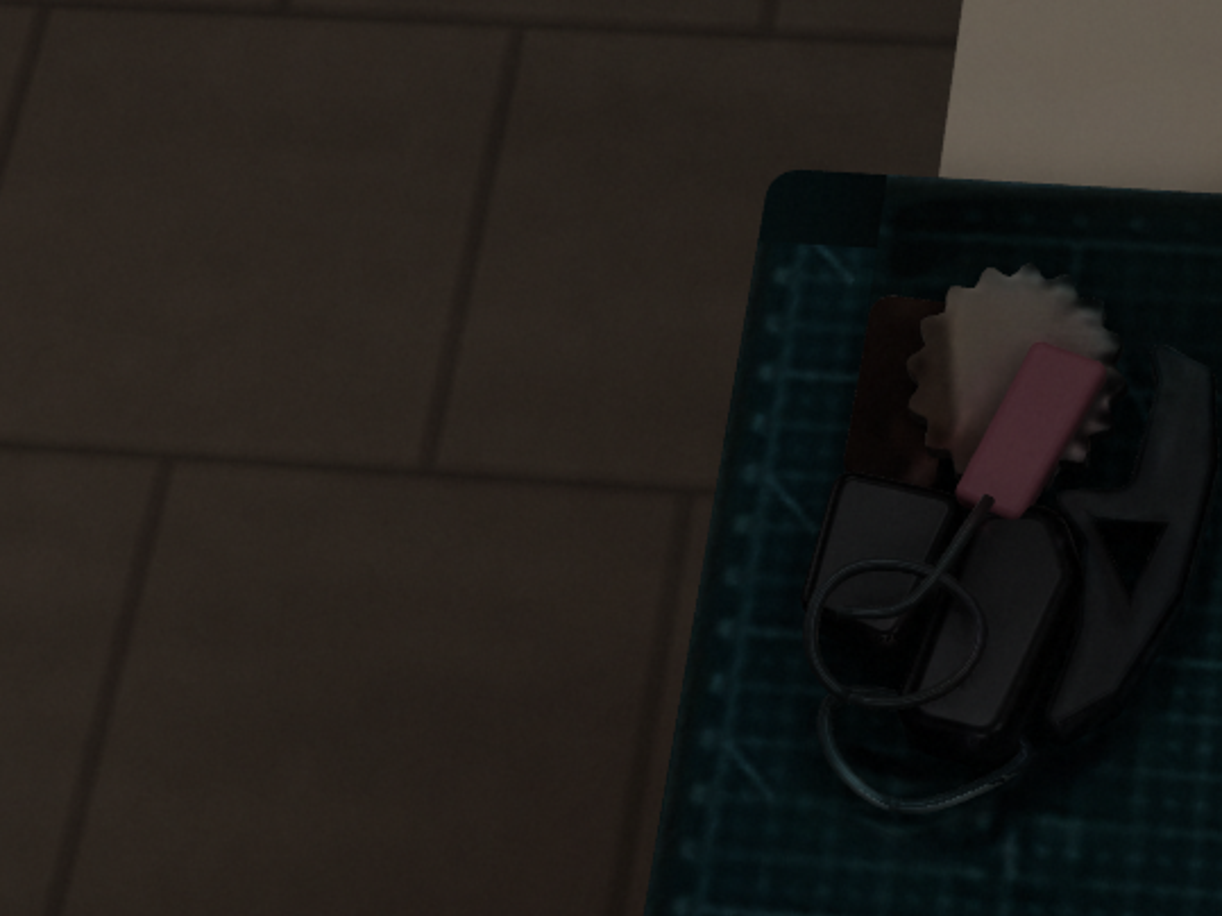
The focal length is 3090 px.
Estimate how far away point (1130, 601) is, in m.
0.514
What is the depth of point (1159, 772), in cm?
51.1
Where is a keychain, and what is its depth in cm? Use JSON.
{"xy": [989, 368], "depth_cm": 53.7}
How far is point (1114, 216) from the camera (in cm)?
56.0
